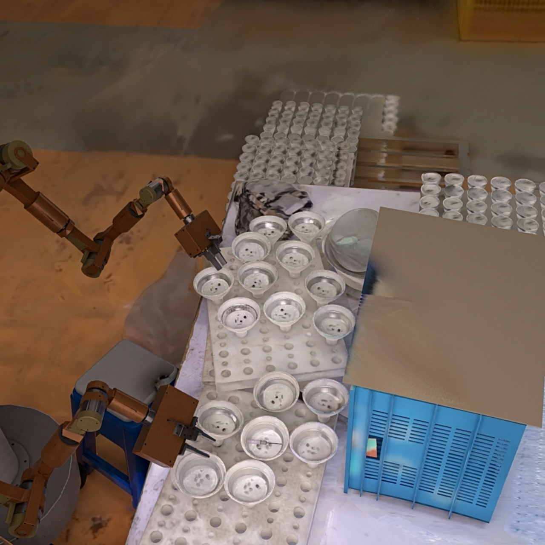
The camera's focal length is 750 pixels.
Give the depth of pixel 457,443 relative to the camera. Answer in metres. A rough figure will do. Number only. 1.6
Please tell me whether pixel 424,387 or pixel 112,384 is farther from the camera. pixel 112,384
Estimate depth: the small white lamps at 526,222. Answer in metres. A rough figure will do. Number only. 2.3
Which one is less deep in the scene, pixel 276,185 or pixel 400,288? pixel 400,288
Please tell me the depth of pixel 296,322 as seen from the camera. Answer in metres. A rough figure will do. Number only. 2.2
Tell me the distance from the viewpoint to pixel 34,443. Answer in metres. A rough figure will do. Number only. 2.5
